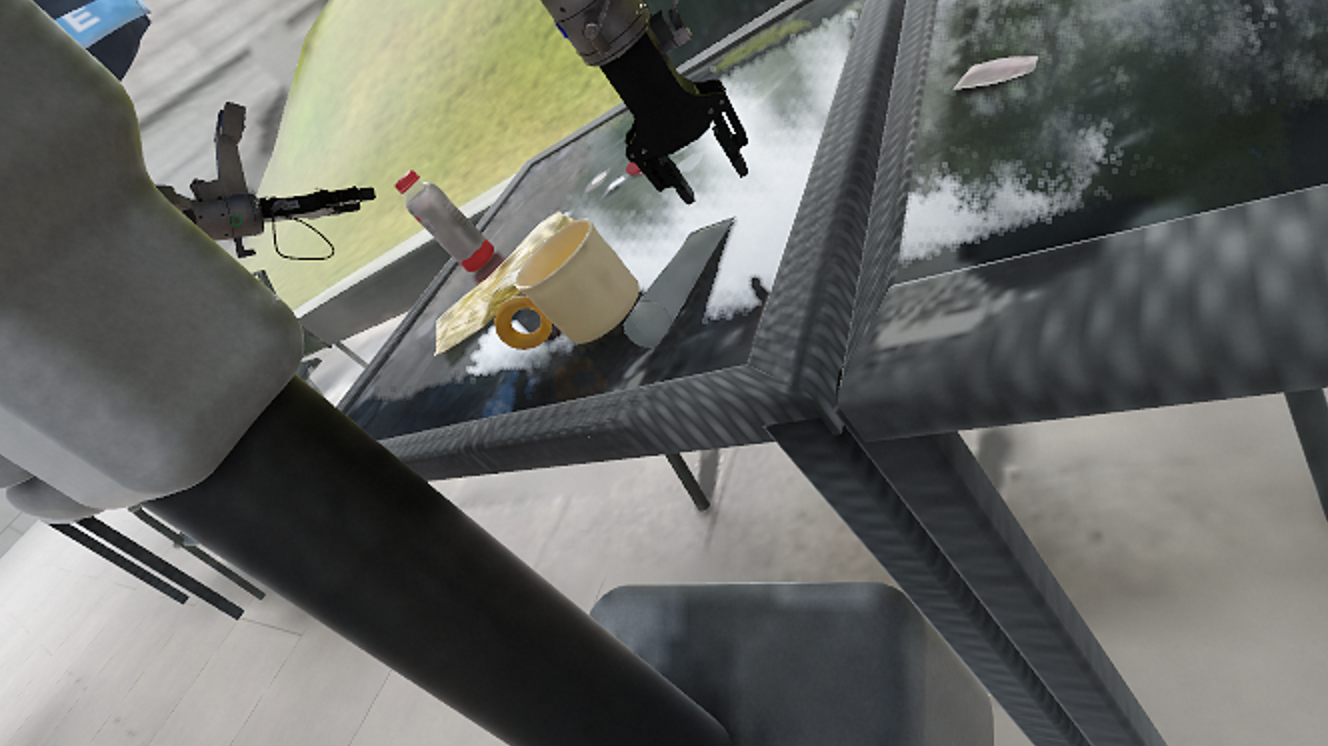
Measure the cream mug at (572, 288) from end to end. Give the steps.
Actual size: about 13.9 cm
Opposite edges: (504, 342), (617, 254)
Size in pixels = sqrt((617 - 504)^2 + (342 - 254)^2) = 143 px
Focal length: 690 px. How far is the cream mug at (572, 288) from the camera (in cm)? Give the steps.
Distance from the camera = focal length * actual size / size in pixels = 690 * 13.9 / 143 = 67.1 cm
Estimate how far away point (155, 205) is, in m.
0.424
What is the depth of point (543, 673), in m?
0.568
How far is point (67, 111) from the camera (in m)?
0.366
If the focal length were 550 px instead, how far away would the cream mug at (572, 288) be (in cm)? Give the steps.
Distance from the camera = focal length * actual size / size in pixels = 550 * 13.9 / 143 = 53.5 cm
